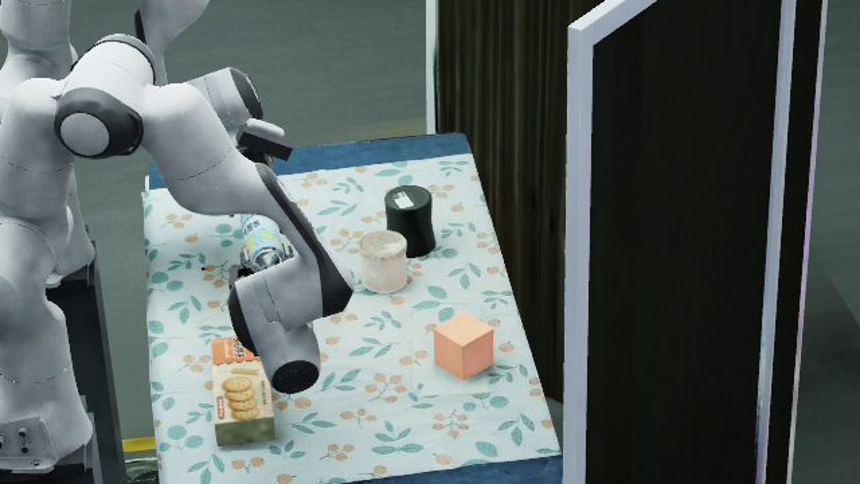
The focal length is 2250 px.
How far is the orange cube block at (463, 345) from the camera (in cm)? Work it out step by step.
Actual span ≈ 11.1 cm
Edges: (462, 313), (465, 380)
Span in the image = √((465 - 462)² + (380 - 313)²) = 67 px
Distance = focal length × actual span / span in the image = 2250 × 11.1 / 67 = 372.8 cm
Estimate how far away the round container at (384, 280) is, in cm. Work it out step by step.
Actual span ≈ 7.7 cm
Edges: (361, 274), (407, 272)
Span in the image = √((407 - 361)² + (274 - 272)²) = 46 px
Distance = focal length × actual span / span in the image = 2250 × 7.7 / 46 = 376.6 cm
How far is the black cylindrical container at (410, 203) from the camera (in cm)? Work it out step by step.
Actual span ≈ 12.6 cm
Edges: (406, 185), (413, 257)
Span in the image = √((413 - 406)² + (257 - 185)²) = 72 px
Distance = focal length × actual span / span in the image = 2250 × 12.6 / 72 = 393.8 cm
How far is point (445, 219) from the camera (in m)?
3.973
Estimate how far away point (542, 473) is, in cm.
338.0
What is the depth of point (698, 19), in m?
2.699
